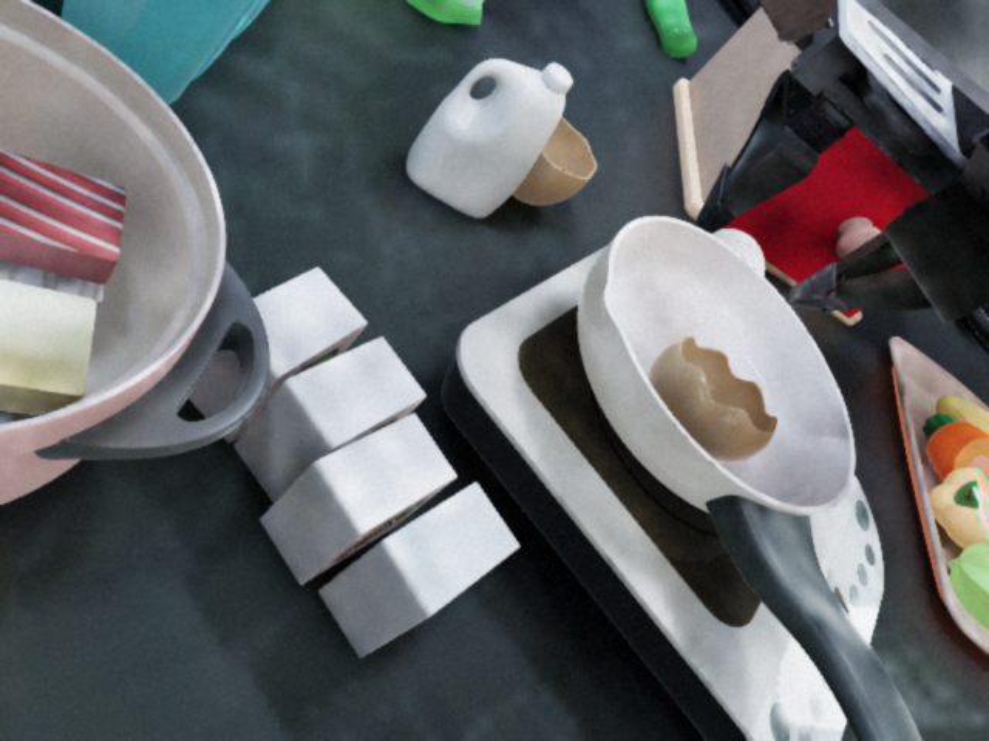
Input: What would the small white toy jug near (455, 152) measure tip to tip? Report lengths in cm. Number only.
Output: 6.3
Input: For a 3 cm opening, is the small white toy jug near (455, 152) narrow enough? (Y/N)
Output: N
Input: How long is the white block near (380, 474) in reality? Report lengths in cm. Number only.
Output: 4.8
